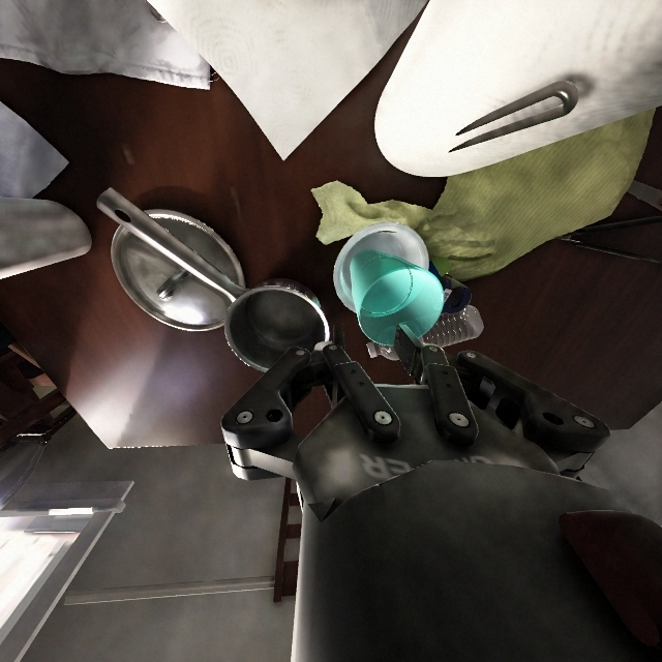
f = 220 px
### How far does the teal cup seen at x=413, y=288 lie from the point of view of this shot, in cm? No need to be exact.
27 cm

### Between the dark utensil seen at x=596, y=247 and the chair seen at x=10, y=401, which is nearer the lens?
the dark utensil

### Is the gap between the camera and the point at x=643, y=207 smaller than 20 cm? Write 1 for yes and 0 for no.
0

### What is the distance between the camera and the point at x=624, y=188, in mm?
283 mm

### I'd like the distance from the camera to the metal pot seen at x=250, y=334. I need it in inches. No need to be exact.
15 in

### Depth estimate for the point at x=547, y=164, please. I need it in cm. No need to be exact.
26 cm

